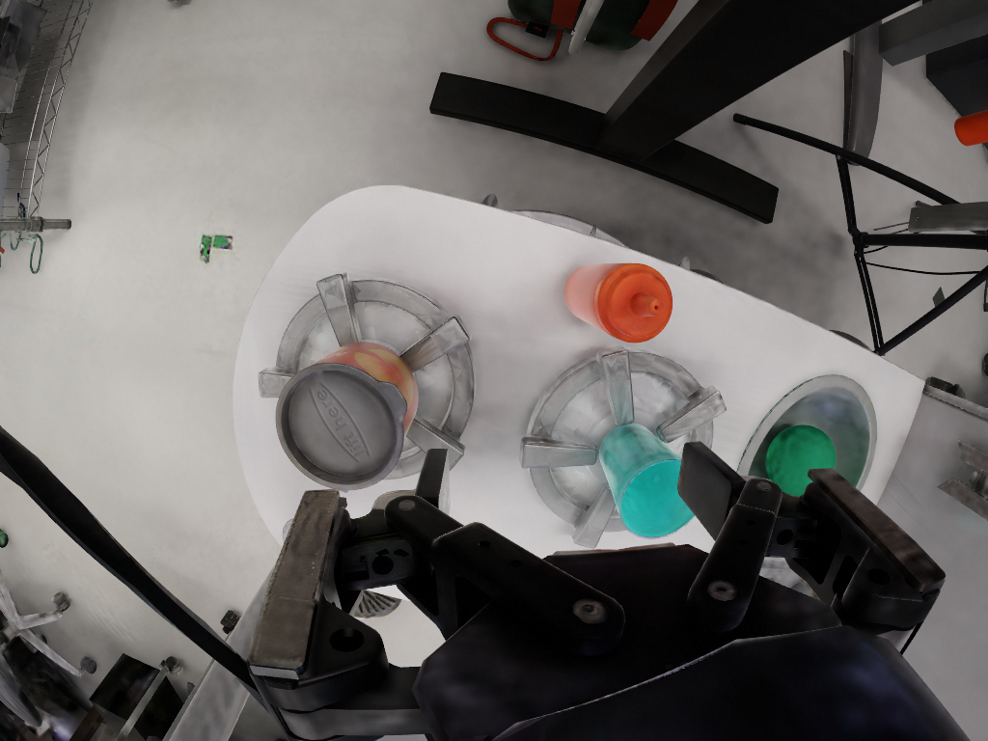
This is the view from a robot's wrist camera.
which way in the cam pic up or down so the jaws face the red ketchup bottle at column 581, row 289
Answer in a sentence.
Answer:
That's a move up.
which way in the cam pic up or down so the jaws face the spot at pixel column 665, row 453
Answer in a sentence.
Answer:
That's a move down.
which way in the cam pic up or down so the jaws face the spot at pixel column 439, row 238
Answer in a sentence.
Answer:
That's a move up.
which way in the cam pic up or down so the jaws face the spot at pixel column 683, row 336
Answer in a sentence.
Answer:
That's a move up.
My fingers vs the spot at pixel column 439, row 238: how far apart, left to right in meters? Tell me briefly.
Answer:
Maybe 0.058 m left.
